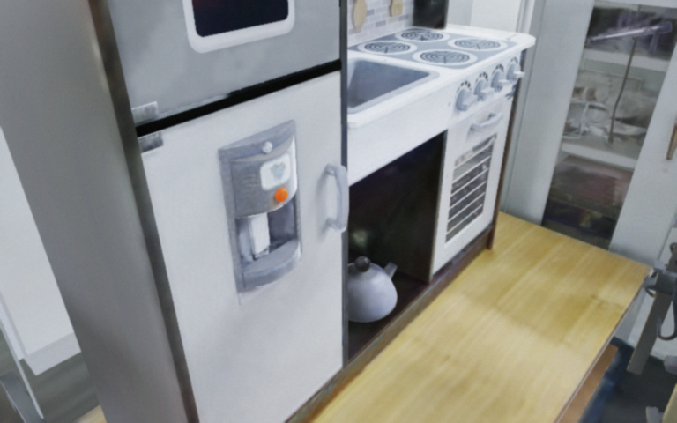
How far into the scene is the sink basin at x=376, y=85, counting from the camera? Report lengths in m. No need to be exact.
0.92 metres.
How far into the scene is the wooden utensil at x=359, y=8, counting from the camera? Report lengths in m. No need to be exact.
1.02 metres.
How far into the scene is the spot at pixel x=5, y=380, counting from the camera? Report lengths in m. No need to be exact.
1.26 metres.
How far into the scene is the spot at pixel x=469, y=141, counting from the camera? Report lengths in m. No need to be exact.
1.02 metres.
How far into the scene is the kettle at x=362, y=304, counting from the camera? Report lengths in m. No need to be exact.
0.94 metres.
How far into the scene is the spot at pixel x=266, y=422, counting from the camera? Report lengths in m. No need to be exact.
0.75 metres.
